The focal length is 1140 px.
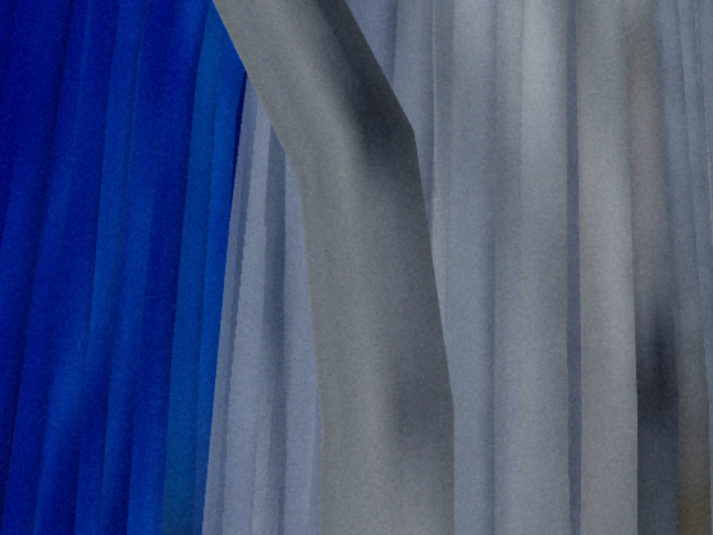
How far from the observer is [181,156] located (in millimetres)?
157

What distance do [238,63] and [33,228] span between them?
0.119 feet

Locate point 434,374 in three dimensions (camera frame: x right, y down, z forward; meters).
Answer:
(0.004, 0.006, 0.063)

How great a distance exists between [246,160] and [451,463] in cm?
8.6

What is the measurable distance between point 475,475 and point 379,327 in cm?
5.0

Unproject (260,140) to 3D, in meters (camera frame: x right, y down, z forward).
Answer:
(-0.011, -0.015, 0.138)

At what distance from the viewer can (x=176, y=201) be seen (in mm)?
156

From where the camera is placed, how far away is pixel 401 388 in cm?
6.1

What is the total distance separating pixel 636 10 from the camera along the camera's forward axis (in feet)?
0.381

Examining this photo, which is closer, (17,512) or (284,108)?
(284,108)

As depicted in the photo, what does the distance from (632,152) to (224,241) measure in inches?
2.62

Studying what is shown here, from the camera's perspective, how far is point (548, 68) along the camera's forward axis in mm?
116

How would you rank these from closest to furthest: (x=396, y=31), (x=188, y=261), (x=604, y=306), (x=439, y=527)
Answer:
(x=439, y=527), (x=604, y=306), (x=396, y=31), (x=188, y=261)

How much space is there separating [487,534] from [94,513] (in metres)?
0.057

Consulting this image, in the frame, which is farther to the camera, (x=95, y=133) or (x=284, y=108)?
(x=95, y=133)

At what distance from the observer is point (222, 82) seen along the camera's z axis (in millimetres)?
163

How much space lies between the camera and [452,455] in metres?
0.063

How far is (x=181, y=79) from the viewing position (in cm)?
15.9

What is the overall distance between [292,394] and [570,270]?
0.107 ft

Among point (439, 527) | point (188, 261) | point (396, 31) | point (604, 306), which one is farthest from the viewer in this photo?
point (188, 261)

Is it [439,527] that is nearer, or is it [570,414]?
[439,527]

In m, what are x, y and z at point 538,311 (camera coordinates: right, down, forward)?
(0.018, 0.004, 0.111)

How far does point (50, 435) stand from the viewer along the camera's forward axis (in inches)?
5.73
